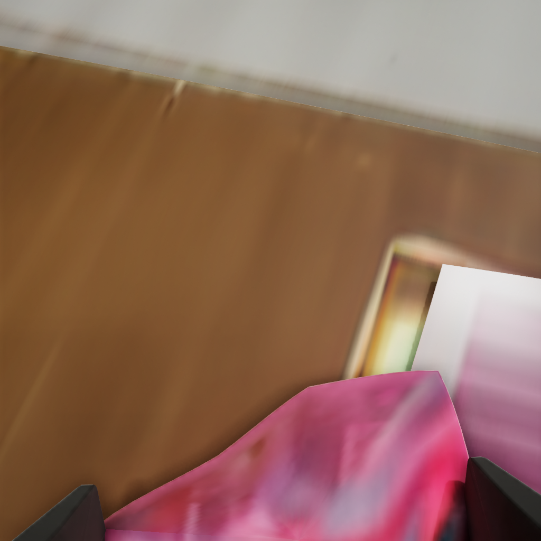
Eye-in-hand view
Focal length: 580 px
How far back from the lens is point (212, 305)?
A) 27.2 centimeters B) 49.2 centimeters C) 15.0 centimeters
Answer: C
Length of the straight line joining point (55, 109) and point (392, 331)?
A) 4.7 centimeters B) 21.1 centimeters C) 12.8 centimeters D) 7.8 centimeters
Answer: C
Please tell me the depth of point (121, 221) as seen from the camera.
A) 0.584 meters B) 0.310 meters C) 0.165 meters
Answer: C
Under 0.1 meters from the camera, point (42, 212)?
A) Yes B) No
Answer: B
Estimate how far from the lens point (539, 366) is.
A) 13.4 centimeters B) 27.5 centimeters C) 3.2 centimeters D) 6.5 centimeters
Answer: A
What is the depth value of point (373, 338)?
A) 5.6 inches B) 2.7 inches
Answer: A
